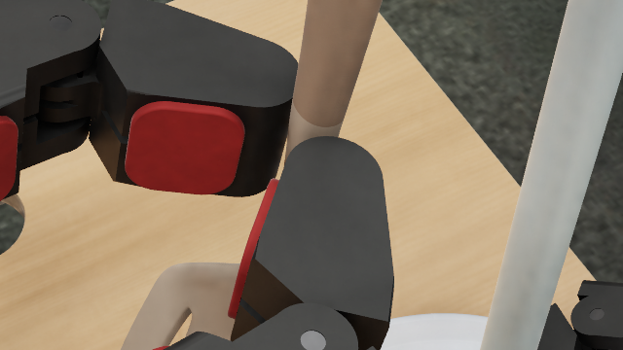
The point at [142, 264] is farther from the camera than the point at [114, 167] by 0.317 m.
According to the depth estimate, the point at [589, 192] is 1.522 m from the camera.
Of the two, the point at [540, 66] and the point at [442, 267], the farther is the point at [540, 66].
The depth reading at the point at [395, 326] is 0.696 m.
